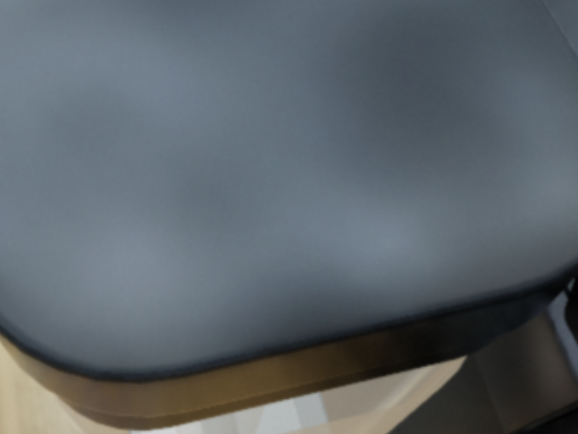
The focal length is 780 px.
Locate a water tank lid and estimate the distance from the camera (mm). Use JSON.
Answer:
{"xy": [150, 61], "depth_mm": 95}

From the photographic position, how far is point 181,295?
0.264ft

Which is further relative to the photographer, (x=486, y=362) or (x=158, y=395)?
(x=486, y=362)

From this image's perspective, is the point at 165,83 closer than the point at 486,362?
Yes

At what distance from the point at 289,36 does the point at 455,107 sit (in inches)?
0.88

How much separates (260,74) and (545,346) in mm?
68

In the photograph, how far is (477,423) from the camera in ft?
0.551

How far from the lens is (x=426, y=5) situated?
103 mm

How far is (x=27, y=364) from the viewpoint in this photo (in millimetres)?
82

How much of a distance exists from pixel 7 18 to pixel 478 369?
0.366ft

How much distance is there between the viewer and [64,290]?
80mm

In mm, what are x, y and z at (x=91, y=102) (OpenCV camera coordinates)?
(-24, -14, 92)

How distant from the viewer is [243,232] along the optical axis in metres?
0.085

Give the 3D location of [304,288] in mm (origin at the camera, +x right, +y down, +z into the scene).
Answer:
(1, 7, 82)

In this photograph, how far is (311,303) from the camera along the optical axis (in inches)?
3.20

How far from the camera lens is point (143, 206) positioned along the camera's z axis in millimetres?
85

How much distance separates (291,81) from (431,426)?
12.8 cm
